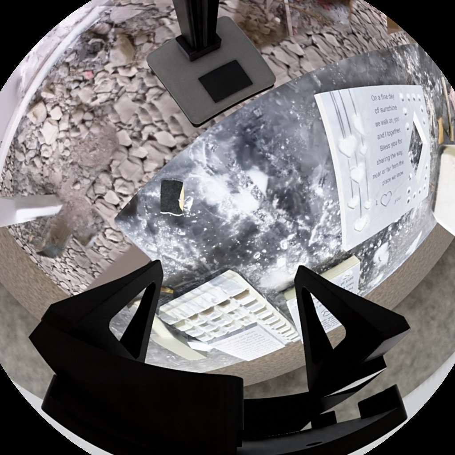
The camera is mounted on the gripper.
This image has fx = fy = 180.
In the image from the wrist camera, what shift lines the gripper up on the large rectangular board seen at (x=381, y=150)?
Shift 218 millimetres to the right and 91 millimetres up.

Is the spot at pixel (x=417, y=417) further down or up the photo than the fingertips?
The spot at pixel (x=417, y=417) is further down in the photo.

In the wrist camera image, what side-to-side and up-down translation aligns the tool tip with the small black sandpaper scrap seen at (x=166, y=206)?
Move 76 millimetres to the left and 2 millimetres up.

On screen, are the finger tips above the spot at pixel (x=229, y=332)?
Yes.

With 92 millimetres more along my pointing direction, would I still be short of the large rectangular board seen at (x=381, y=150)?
yes

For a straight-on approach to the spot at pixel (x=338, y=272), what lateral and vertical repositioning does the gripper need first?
194 millimetres to the right and 123 millimetres down, roughly.

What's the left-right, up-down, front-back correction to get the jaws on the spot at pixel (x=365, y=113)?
Travel 176 millimetres to the right, 136 millimetres up and 127 millimetres forward.

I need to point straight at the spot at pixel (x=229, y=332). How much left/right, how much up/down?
Jog 1 millimetre to the left and 253 millimetres down.

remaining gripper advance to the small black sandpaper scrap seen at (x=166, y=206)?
105 millimetres ahead.

